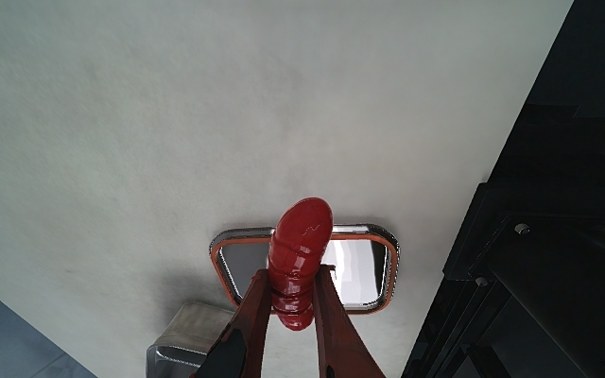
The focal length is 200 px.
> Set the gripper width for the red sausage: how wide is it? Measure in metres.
It measures about 0.026 m.
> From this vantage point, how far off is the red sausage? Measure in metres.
About 0.109 m.
